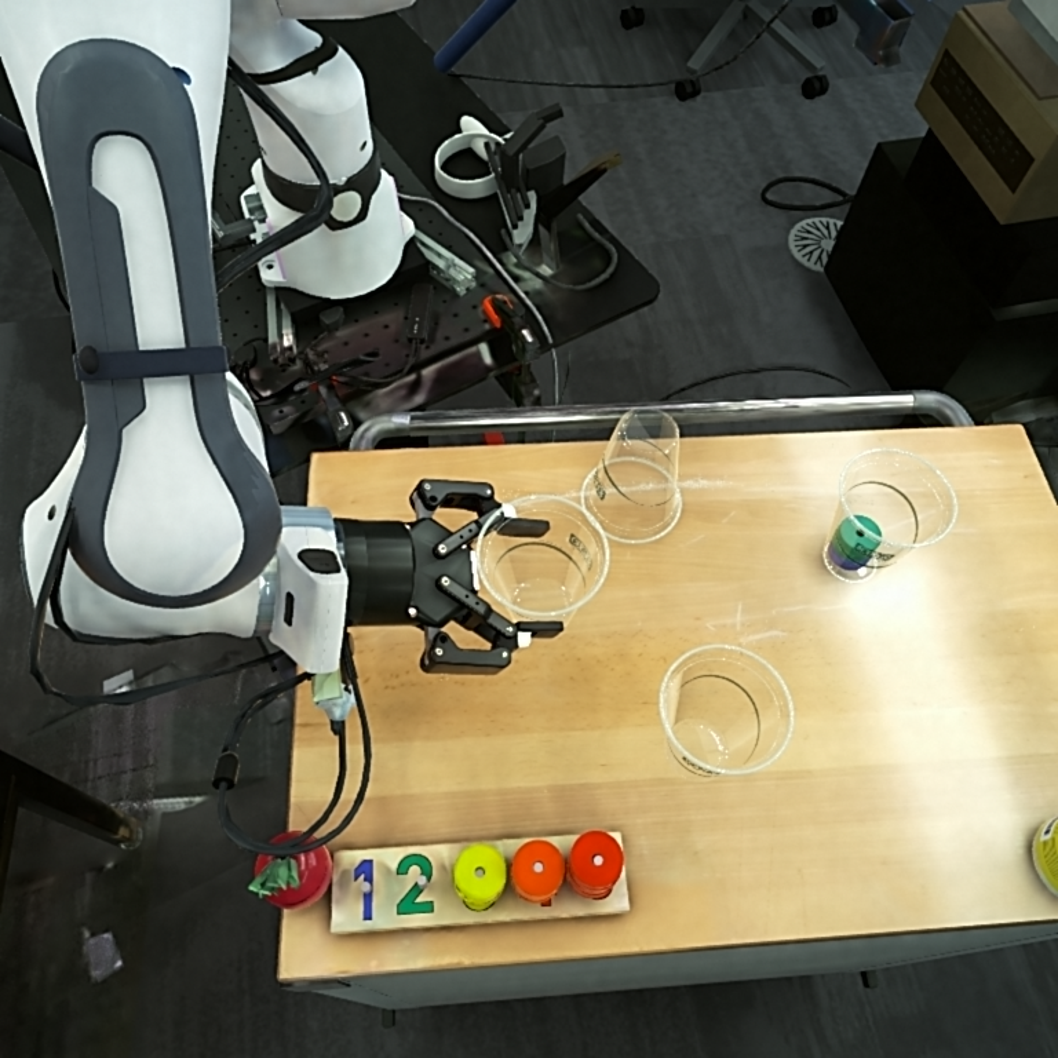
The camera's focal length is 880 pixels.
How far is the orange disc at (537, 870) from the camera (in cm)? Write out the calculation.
True size ~ 3.7 cm
Opposite edges: (537, 840), (537, 897)
Size in pixels = 897 - 840 = 57 px
Distance = focal length * true size / size in pixels = 880 * 3.7 / 57 = 57.1 cm
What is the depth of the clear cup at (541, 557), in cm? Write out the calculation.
True size ~ 9.4 cm
Opposite edges: (498, 601), (588, 511)
Size in pixels = sqrt((588 - 498)**2 + (601 - 511)**2) = 127 px
Distance = focal length * true size / size in pixels = 880 * 9.4 / 127 = 65.1 cm
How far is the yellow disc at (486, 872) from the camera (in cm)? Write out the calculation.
True size ~ 3.7 cm
Opposite edges: (453, 872), (506, 872)
Size in pixels = 506 - 453 = 53 px
Distance = focal length * true size / size in pixels = 880 * 3.7 / 53 = 61.4 cm
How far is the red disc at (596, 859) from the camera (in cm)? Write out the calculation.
True size ~ 3.7 cm
Opposite edges: (596, 831), (596, 888)
Size in pixels = 888 - 831 = 57 px
Distance = focal length * true size / size in pixels = 880 * 3.7 / 57 = 57.1 cm
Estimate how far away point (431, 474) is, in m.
0.83
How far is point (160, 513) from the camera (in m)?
0.41
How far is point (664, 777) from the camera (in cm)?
69.4
